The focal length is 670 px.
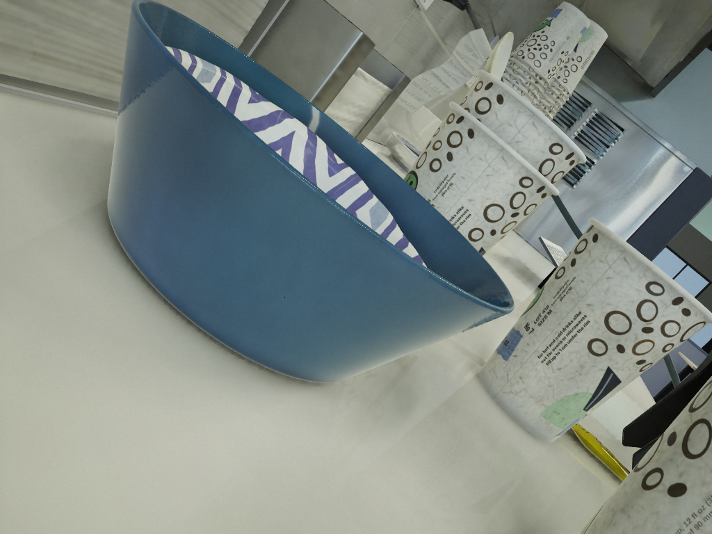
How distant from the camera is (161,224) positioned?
0.670ft

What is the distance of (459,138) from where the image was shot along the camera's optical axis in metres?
0.399

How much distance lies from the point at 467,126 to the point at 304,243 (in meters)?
0.239

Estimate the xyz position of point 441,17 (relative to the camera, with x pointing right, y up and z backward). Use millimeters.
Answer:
(137, 398, -1069)

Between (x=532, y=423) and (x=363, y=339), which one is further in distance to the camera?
(x=532, y=423)

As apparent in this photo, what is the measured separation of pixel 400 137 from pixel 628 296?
0.944m

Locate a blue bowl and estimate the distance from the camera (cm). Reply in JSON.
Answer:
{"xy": [311, 272], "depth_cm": 19.0}

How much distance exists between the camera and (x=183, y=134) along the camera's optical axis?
0.610 ft

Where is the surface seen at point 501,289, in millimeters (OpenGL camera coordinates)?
(59, -9, -271)

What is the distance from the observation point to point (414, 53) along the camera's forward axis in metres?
1.090

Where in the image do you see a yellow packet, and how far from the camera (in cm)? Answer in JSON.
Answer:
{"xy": [602, 456], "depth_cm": 43.0}

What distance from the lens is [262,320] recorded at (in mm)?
207

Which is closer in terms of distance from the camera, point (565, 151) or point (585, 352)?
point (585, 352)

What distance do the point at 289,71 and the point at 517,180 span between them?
0.148 meters

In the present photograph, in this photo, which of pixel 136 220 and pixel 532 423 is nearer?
pixel 136 220

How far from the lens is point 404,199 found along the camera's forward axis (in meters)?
0.334

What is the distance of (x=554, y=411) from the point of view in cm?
37.5

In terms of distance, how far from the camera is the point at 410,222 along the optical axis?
32.8 centimetres

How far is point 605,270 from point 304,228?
0.230m
